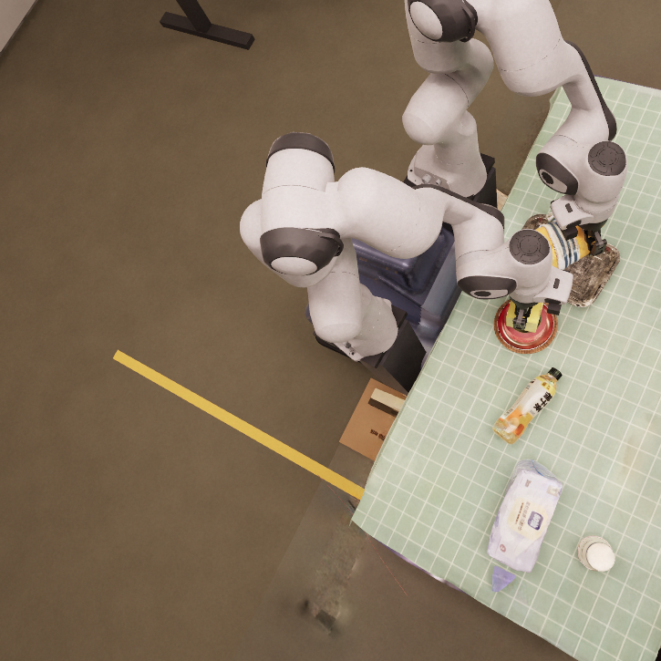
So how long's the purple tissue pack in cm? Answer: 23.9 cm
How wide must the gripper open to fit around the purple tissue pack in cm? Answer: 10.7 cm
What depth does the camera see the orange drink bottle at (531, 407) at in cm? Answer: 126.6 cm
